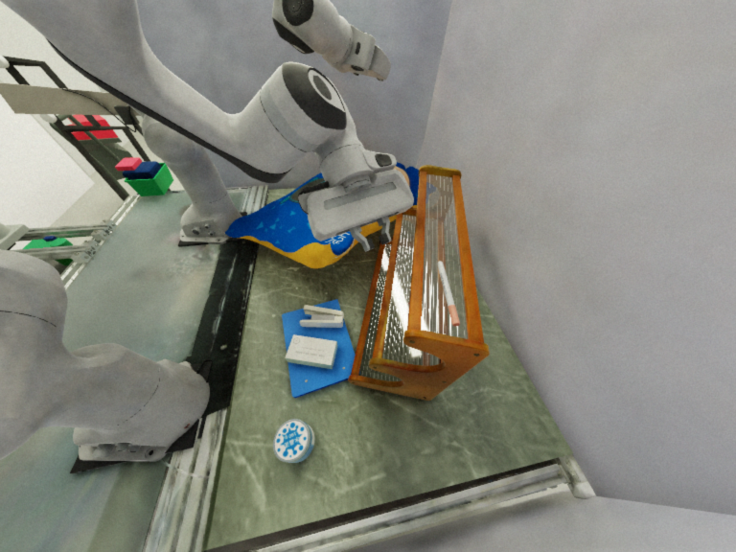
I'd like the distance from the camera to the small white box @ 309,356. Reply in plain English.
The scene depth at the small white box @ 309,356 is 53.2 cm.
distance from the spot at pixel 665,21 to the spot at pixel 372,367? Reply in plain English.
The Euclidean distance from the spot at pixel 665,21 to the spot at pixel 372,367 measures 63.7 cm.
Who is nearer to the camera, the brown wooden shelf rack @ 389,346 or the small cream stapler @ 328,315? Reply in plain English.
Measured from the camera, the closer of the brown wooden shelf rack @ 389,346 and the small cream stapler @ 328,315 is the brown wooden shelf rack.
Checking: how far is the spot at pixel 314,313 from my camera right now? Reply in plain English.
Looking through the camera, the spot at pixel 314,313 is about 61.4 cm away.
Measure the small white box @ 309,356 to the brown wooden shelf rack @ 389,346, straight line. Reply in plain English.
The Euclidean distance from the small white box @ 309,356 to the brown wooden shelf rack @ 389,346 measures 20.8 cm.
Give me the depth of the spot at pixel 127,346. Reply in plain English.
The distance between the camera and the spot at pixel 127,346 comes out to 57.4 cm.
